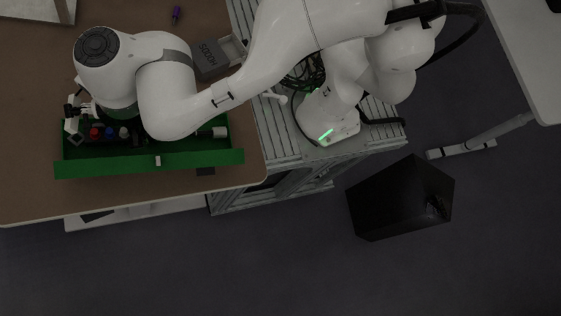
lens-to-point at (131, 20) distance - 1.048m
lens-to-point at (399, 171) distance - 1.662m
lens-to-point at (172, 19) distance - 1.086m
lens-to-point at (398, 129) distance - 1.400m
lens-to-grey box at (218, 51) distance - 1.042m
lens-to-point at (14, 86) distance - 0.904m
3D dist the point at (399, 171) to the grey box at (218, 51) - 0.963m
